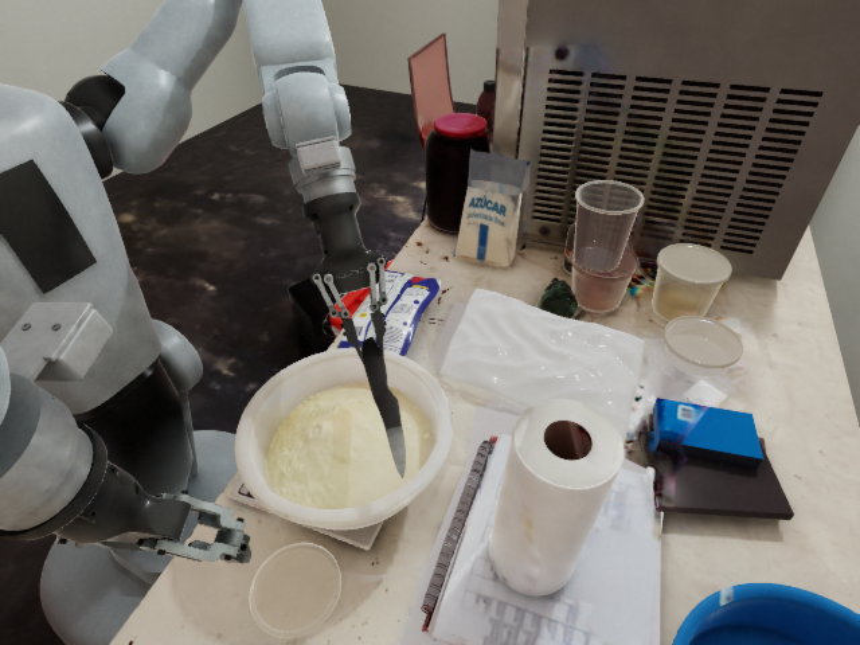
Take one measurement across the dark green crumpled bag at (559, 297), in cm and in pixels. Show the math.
Real span ≈ 6.8 cm
Endpoints: (544, 291), (578, 304)
Span in the image = √((578 − 544)² + (304 − 291)²) = 36 px
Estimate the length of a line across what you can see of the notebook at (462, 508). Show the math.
Real span ≈ 24.7 cm
Endpoints: (423, 612), (490, 436)
Span in the image = √((490 − 423)² + (612 − 436)²) = 188 px
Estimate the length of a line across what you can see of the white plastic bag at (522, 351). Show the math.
Real span ≈ 34.0 cm
Endpoints: (444, 324), (635, 391)
Span in the image = √((635 − 444)² + (391 − 324)²) = 202 px
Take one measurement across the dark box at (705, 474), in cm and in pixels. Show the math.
Real span ≈ 16.3 cm
Endpoints: (646, 471), (777, 479)
Span in the image = √((777 − 646)² + (479 − 471)²) = 131 px
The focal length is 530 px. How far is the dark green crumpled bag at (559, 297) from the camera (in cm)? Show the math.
Depth = focal length × real span ÷ span in the image = 530 × 6.8 ÷ 36 = 100.1 cm
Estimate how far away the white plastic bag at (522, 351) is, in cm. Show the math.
Depth = focal length × real span ÷ span in the image = 530 × 34.0 ÷ 202 = 89.2 cm
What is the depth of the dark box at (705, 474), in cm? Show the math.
Depth = focal length × real span ÷ span in the image = 530 × 16.3 ÷ 131 = 65.9 cm
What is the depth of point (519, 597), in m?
0.602
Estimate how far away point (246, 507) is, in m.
0.717
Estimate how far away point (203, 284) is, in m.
2.384
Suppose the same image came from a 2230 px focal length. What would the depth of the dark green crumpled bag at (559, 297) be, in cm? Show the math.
Depth = focal length × real span ÷ span in the image = 2230 × 6.8 ÷ 36 = 421.2 cm
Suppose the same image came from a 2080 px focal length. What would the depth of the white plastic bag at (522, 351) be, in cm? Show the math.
Depth = focal length × real span ÷ span in the image = 2080 × 34.0 ÷ 202 = 350.1 cm
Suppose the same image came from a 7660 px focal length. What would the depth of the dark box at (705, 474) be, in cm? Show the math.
Depth = focal length × real span ÷ span in the image = 7660 × 16.3 ÷ 131 = 953.1 cm
